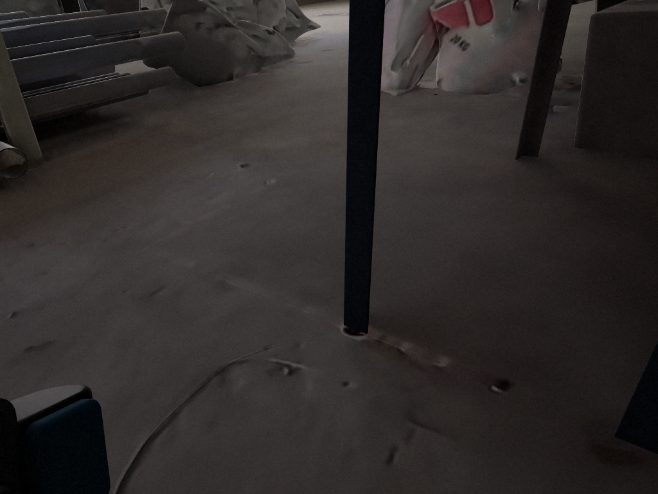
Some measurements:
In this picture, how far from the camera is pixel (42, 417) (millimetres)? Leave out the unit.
96
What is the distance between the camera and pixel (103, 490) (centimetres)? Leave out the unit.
10.5
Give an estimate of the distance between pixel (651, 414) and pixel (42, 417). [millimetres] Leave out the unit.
678
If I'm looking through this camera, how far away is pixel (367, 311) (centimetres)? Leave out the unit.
84.5
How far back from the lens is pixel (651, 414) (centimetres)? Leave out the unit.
59.4
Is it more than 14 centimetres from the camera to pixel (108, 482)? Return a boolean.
False
